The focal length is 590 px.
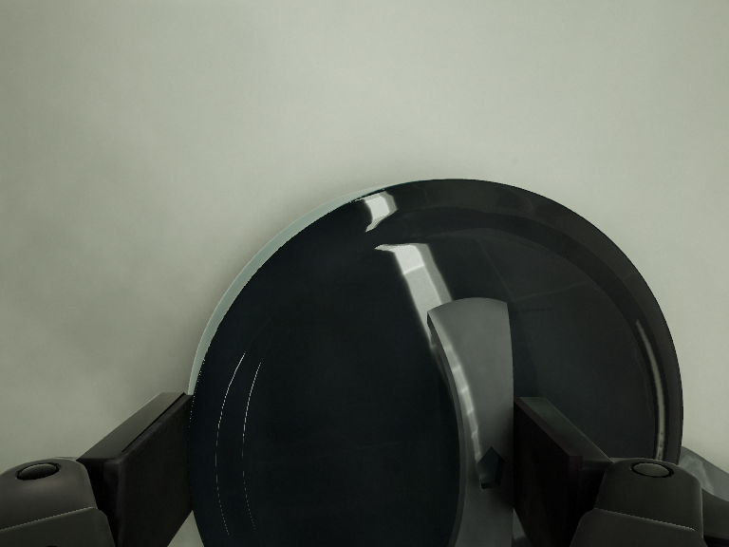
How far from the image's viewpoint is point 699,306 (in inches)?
7.28

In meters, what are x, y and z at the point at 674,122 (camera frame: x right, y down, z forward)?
(0.094, -0.046, 0.178)

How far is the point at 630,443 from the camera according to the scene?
131mm

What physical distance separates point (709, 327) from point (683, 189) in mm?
45

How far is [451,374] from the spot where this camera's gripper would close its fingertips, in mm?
30

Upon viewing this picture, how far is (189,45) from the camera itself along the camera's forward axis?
0.492 ft

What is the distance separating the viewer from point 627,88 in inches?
6.86

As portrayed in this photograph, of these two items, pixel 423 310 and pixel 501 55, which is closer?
pixel 423 310

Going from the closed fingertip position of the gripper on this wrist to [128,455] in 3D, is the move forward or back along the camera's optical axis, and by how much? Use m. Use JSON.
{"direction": "back", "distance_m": 0.041}

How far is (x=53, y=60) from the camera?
14.4 centimetres

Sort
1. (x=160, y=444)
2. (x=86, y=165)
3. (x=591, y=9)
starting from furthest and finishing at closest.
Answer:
(x=591, y=9) > (x=86, y=165) > (x=160, y=444)

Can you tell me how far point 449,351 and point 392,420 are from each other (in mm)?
18

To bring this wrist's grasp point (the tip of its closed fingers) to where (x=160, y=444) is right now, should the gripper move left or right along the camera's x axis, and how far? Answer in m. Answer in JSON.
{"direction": "left", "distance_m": 0.033}

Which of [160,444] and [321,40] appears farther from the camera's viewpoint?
[321,40]

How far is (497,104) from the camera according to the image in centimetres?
16.7

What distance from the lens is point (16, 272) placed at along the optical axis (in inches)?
5.75

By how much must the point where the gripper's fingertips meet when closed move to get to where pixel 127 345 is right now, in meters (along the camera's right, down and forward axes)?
(-0.059, -0.017, 0.023)

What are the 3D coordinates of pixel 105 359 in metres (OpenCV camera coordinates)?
(-0.067, 0.022, 0.152)

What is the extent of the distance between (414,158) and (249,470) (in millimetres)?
93

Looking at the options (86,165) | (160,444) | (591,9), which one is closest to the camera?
(160,444)

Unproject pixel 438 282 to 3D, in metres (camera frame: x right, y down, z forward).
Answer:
(0.015, 0.002, 0.119)

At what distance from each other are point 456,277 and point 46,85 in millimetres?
110

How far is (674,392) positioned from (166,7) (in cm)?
15.5

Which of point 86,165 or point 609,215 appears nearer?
point 86,165

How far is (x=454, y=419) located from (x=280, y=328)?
0.132 ft

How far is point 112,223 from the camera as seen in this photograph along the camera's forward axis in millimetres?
150

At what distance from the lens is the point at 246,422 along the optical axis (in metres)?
0.11
